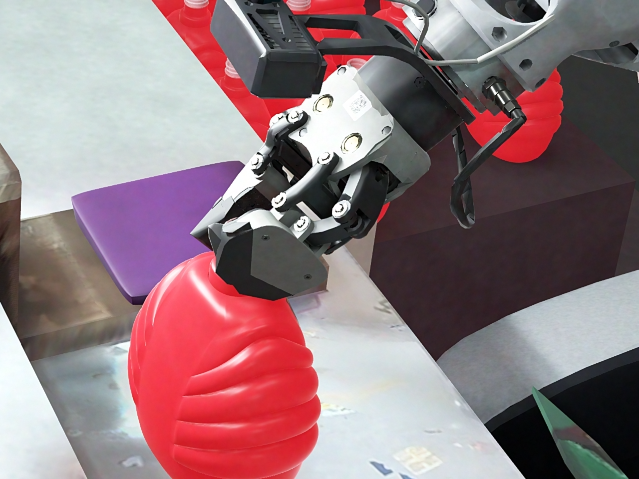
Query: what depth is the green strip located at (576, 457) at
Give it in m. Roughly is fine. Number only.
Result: 1.3
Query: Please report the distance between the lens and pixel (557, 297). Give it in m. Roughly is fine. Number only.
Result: 2.2
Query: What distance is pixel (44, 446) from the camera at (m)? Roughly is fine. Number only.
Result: 1.1
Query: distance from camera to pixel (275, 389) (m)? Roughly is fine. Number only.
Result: 1.2
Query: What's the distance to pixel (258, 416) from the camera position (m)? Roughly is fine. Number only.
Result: 1.2
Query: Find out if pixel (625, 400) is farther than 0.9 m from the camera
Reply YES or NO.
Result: YES
